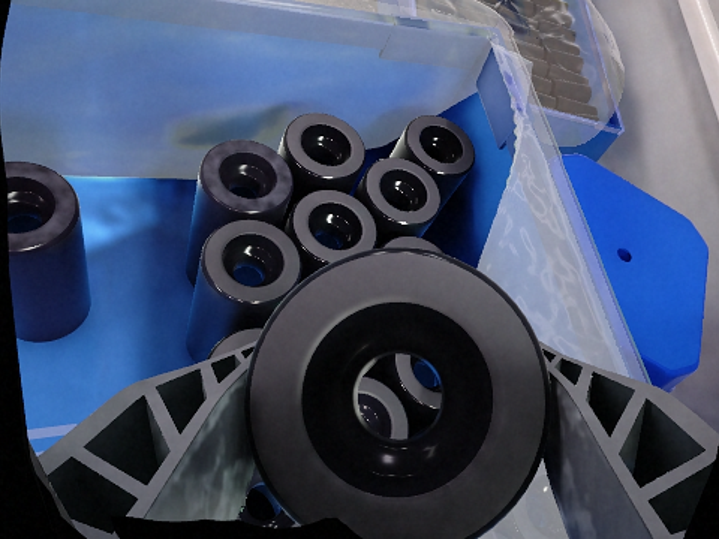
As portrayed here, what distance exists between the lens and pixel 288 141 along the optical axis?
0.370m

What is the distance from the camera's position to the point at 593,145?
1.454m

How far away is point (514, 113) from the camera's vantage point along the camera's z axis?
0.369 m

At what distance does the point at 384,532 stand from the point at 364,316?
35mm

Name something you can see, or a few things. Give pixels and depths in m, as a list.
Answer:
- black tube (448, 166): 0.401 m

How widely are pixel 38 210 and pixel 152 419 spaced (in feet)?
0.852

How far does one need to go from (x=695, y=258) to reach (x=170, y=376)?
0.964 metres

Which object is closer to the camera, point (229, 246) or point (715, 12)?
point (229, 246)

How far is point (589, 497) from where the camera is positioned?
0.086 m

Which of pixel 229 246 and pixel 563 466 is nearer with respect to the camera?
pixel 563 466

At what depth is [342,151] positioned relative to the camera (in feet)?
1.286

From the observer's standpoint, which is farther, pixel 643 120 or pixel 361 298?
pixel 643 120

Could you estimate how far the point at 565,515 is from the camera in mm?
97

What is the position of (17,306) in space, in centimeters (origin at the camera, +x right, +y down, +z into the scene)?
(-17.9, 1.9, 33.9)

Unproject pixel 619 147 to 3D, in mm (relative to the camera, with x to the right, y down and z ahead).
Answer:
(673, -316, 1552)

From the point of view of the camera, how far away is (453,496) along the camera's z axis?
9.7 centimetres

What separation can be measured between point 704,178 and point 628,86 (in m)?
0.432

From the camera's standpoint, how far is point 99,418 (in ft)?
0.304
